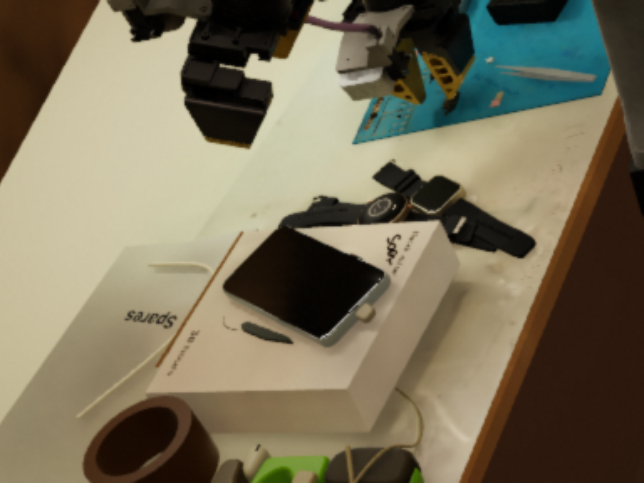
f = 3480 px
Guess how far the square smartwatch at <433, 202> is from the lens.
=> about 2.88 m
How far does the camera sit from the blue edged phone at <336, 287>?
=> about 2.76 m
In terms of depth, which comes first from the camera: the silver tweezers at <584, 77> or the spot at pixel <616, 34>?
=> the spot at pixel <616, 34>
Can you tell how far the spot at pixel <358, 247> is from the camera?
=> about 2.81 m
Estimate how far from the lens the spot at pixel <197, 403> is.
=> about 2.80 m
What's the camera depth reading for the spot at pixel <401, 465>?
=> about 2.63 m
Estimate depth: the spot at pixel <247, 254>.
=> about 2.89 m
